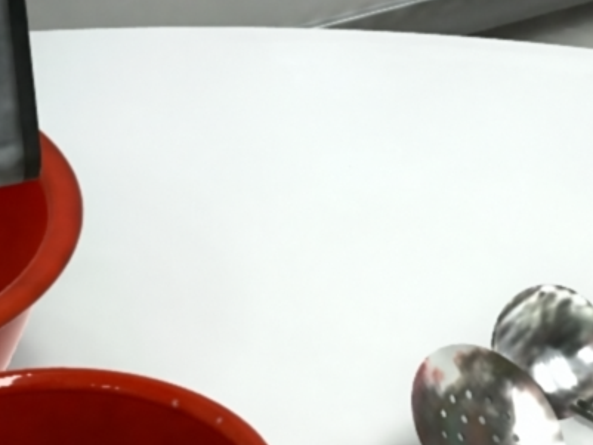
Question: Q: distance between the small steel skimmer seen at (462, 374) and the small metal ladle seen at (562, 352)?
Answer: 4.8 cm.

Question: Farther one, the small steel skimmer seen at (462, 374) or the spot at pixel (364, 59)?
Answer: The spot at pixel (364, 59).

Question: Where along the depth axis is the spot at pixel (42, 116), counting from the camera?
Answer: 96.0 cm.

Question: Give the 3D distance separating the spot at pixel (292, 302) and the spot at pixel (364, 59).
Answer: 15.0 cm.

